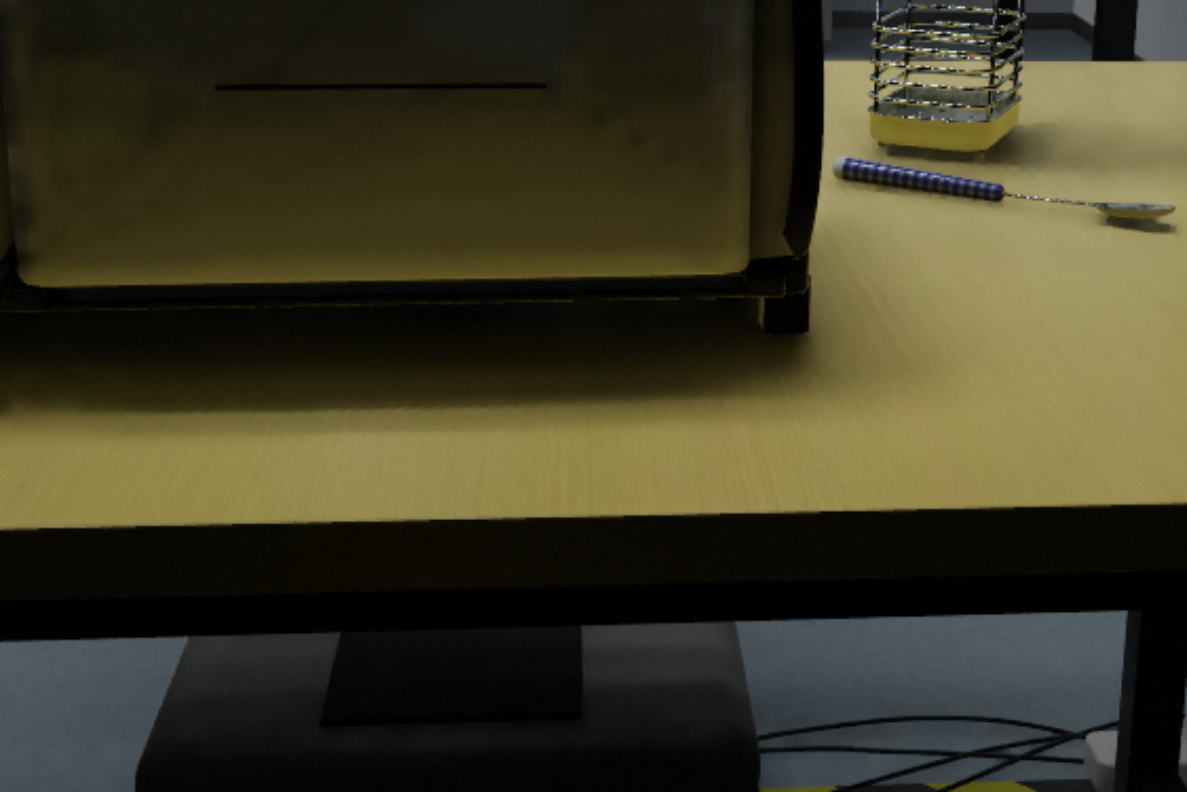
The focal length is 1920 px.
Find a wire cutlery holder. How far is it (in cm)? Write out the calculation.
Pixel: (976, 123)
Endpoints: (874, 51), (1019, 59)
Size in the image = √((1019 − 874)² + (59 − 51)²) = 145 px
Physical size ≈ 8.8 cm
Distance from the camera = focal length × physical size ÷ size in the image = 1920 × 8.8 ÷ 145 = 116.5 cm
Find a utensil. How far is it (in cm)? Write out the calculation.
Pixel: (932, 182)
Endpoints: (832, 167), (1167, 215)
Size in the image = √((1167 − 832)² + (215 − 167)²) = 338 px
Physical size ≈ 18.5 cm
Distance from the camera = focal length × physical size ÷ size in the image = 1920 × 18.5 ÷ 338 = 105.1 cm
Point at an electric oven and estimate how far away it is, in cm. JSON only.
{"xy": [186, 125], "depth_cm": 70.1}
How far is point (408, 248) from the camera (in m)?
0.725
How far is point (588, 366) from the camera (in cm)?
75.4
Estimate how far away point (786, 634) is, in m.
2.037
